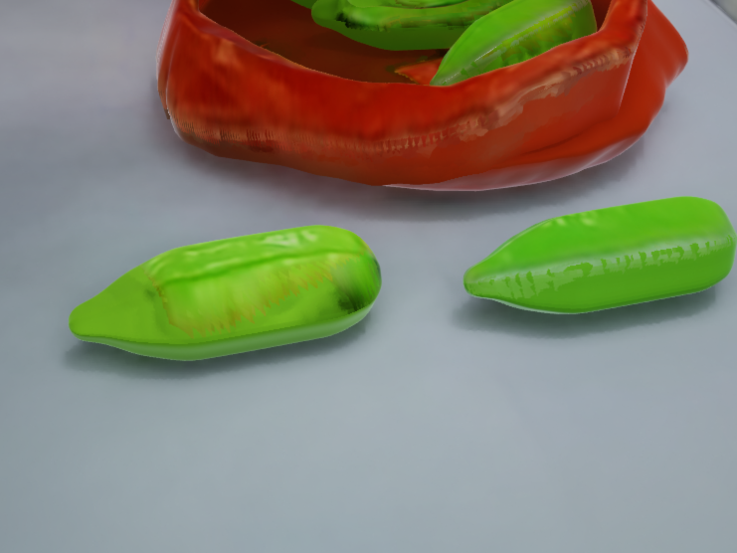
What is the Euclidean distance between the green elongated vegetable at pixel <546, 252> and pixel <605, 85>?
10.9cm
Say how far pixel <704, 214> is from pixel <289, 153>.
Just about 19.3cm.
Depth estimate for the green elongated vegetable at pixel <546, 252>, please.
Maybe 47.4cm.
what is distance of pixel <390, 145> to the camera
Depth: 51.9cm.
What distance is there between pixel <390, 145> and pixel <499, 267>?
They're about 8.3cm apart.
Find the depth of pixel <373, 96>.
The depth is 51.7cm.
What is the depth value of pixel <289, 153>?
It's roughly 54.1cm from the lens.
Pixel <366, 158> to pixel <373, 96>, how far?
About 2.9cm, straight-line.
